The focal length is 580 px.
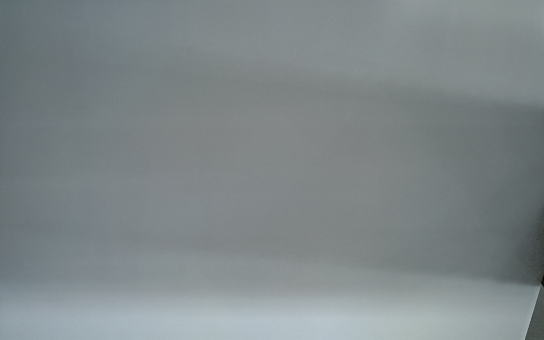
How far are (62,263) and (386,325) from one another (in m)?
0.037

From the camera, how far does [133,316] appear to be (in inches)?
2.63

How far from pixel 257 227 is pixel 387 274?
0.016 meters

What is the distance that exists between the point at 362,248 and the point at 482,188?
0.046 feet

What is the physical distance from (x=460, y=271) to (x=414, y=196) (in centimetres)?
1.2

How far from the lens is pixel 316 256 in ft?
0.208

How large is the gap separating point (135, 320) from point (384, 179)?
3.3 cm

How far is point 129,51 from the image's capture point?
5.2cm

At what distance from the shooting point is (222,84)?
5.4cm

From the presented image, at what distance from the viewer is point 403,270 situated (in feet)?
0.212

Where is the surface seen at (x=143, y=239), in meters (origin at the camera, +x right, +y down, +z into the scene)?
(-0.014, 0.007, 0.062)

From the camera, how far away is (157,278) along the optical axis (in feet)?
0.211

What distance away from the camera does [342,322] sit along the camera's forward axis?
68 mm

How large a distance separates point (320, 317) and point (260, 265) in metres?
0.010

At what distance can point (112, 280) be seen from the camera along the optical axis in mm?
64

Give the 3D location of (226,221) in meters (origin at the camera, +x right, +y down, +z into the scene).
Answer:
(-0.005, 0.005, 0.061)

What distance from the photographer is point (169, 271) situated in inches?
2.51

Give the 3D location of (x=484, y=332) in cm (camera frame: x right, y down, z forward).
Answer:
(2.5, 1.9, 6.9)
